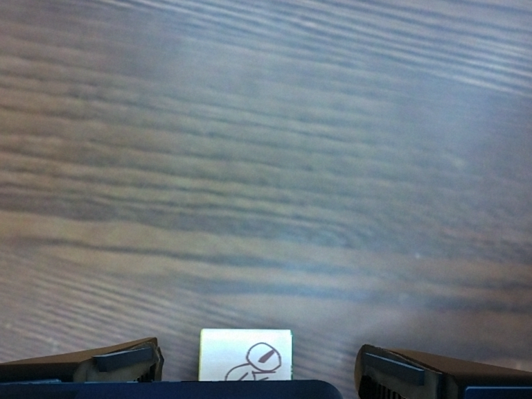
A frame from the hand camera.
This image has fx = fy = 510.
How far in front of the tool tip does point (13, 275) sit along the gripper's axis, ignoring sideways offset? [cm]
3.4 centimeters
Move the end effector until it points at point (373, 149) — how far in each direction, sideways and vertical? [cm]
right by 4.8 centimeters / up by 6.9 centimeters
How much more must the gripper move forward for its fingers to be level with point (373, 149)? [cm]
6.0 centimeters
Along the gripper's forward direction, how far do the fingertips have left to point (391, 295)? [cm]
3.3 centimeters
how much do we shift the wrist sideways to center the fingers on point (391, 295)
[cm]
right by 5.2 centimeters
